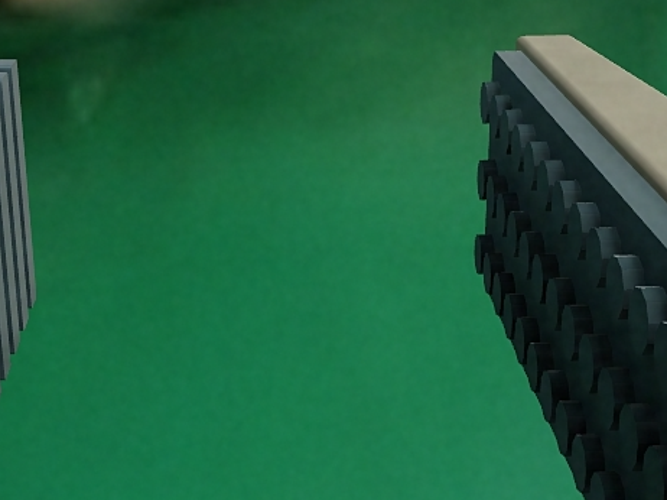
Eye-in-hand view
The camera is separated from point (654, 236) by 2.4 in.
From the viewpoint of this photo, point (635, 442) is 2.4 in away.
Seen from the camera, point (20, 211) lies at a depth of 3.9 in.
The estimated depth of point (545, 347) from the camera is 3.3 in.
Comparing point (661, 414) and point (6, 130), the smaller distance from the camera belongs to point (661, 414).
